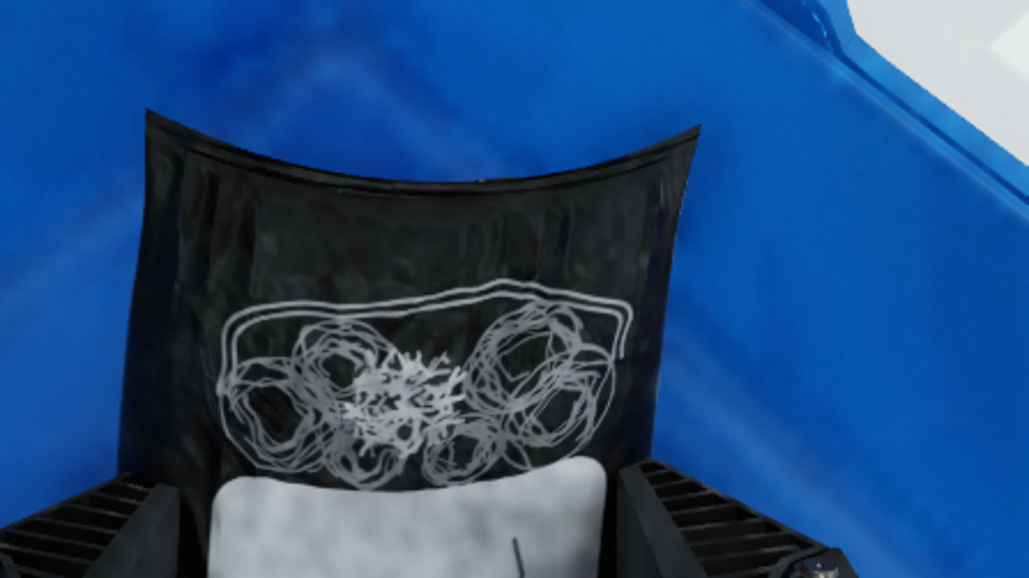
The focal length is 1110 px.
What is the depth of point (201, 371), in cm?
16.2
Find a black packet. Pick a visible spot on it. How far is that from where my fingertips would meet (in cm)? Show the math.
Where the fingertips would meet: at (405, 483), depth: about 18.9 cm
Black packet: at (383, 378), depth: about 15.9 cm
Ahead = object depth - fingertip depth = 15.9 - 18.9 = -3.0 cm
Right of the fingertips: about -0.2 cm
Down from the fingertips: about -2.4 cm
Total distance = sqrt(ahead^2 + right^2 + down^2) = sqrt((-3.0)^2 + (-0.2)^2 + (-2.4)^2) = 3.8 cm
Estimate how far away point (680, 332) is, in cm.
21.9
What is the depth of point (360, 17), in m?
0.24
